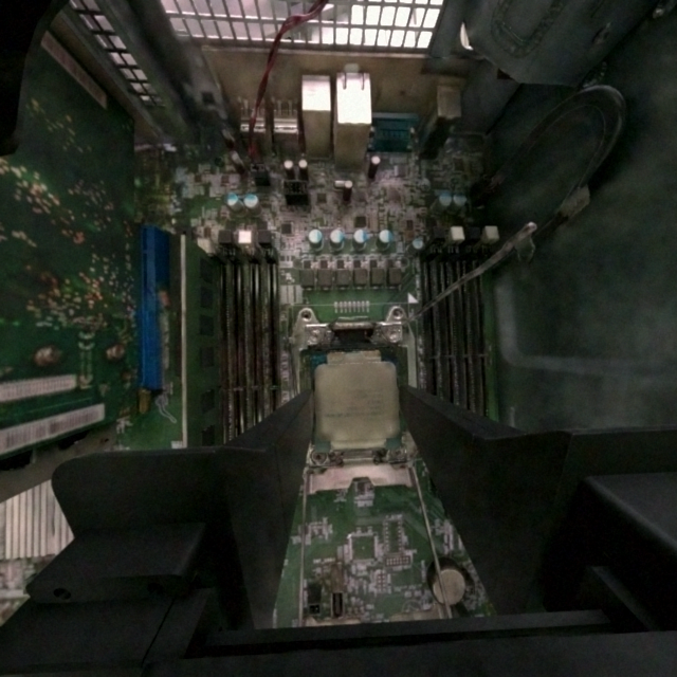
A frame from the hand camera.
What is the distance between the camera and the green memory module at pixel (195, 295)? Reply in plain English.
98 mm.
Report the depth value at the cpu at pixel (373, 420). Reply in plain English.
Approximately 106 mm.
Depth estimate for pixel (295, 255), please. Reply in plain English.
Depth: 128 mm.
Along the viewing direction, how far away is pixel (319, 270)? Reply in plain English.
121 mm or so.
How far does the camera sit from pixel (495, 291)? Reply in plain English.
The camera is 134 mm from pixel (495, 291).
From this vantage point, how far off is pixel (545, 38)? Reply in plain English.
It's about 76 mm away.
